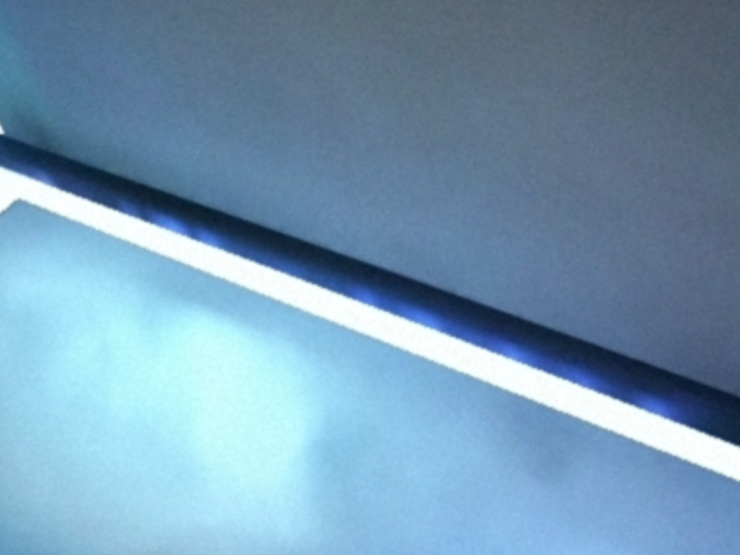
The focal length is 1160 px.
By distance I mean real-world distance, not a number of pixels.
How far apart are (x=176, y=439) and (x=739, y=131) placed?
23.0 cm

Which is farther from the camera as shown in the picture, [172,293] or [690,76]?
[172,293]

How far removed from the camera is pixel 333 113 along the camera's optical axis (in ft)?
1.182

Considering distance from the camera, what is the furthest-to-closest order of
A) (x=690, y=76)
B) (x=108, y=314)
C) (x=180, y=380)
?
(x=108, y=314) > (x=180, y=380) > (x=690, y=76)

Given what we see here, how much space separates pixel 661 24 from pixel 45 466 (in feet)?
0.877

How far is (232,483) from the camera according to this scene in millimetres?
397

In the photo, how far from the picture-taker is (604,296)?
340mm

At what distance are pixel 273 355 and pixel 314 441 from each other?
0.152ft

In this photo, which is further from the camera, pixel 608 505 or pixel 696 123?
pixel 608 505

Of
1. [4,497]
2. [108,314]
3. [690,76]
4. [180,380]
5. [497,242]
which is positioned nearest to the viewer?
[690,76]

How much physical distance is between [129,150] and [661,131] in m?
0.231

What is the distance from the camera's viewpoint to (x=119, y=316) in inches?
18.35

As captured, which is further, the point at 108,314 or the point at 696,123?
the point at 108,314

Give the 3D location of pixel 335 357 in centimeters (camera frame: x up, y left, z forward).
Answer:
(-3.0, 1.3, 43.2)

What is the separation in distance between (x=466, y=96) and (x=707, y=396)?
110mm

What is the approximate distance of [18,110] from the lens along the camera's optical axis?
1.574ft

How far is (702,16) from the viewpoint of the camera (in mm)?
260

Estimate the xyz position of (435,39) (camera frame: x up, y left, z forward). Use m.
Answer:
(0.064, -0.018, 0.314)

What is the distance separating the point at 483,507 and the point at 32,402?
180mm

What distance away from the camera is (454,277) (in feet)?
1.239

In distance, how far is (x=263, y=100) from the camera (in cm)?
37.7

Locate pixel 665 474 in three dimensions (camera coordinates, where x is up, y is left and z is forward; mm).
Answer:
(-63, -95, 374)

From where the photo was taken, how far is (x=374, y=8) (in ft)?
1.051
